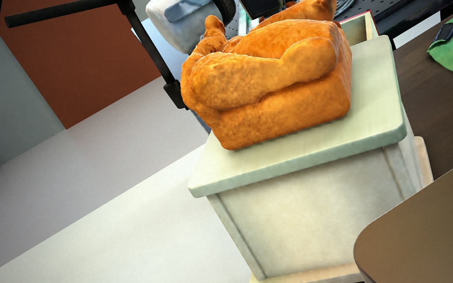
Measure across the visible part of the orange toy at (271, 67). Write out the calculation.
True size ≈ 12.3 cm
Endpoints: (181, 94), (349, 45)
Size in pixels = √((349 − 181)² + (94 − 45)²) = 175 px
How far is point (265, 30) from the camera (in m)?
0.34
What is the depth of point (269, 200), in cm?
34.4
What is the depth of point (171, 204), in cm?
217.9
